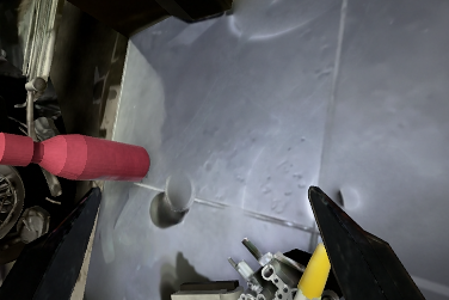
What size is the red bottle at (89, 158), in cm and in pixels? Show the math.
Physical size ~ 17.7 cm
Opposite edges: (33, 149), (149, 169)
Apparent size = sqrt((149 - 33)**2 + (169 - 149)**2) = 118 px
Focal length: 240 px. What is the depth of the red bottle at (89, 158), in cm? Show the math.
Distance = focal length * physical size / apparent size = 240 * 17.7 / 118 = 36.0 cm
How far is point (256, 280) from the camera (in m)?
0.286
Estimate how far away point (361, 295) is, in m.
0.079
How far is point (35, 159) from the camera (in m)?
0.304
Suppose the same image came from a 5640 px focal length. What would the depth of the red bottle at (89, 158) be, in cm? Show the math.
Distance = focal length * physical size / apparent size = 5640 * 17.7 / 118 = 846.0 cm
